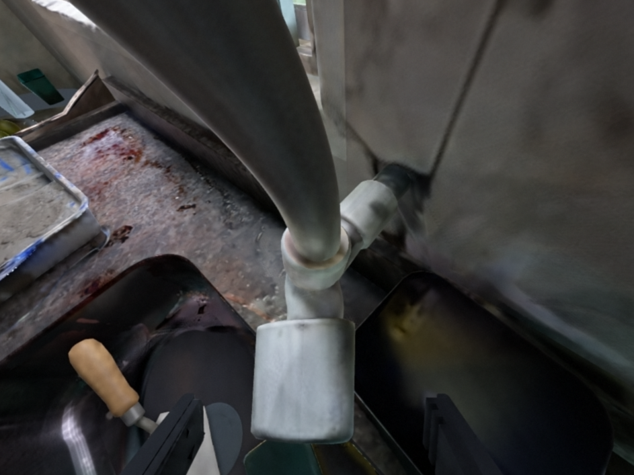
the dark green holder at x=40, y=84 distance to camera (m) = 0.934
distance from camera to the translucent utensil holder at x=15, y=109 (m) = 0.912
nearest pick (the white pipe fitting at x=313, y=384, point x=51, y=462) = white pipe fitting at x=313, y=384
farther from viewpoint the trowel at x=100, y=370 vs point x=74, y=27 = point x=74, y=27
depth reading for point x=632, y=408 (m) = 0.141
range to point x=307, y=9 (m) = 0.153
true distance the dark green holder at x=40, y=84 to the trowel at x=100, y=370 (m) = 1.319
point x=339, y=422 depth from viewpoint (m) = 0.076
